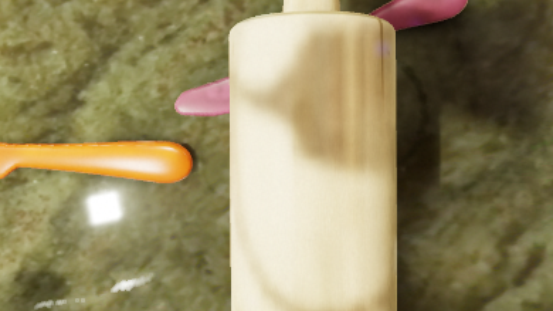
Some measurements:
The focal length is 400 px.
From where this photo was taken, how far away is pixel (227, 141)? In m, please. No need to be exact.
Pixel (227, 141) sits about 0.22 meters away.
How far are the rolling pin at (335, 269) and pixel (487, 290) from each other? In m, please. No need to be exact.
They're about 0.14 meters apart.
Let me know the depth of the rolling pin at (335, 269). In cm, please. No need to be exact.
It's roughly 13 centimeters from the lens.
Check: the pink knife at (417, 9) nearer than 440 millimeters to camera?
yep
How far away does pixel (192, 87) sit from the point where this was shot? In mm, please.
The depth is 220 millimeters.
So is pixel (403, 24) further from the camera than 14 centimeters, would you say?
yep
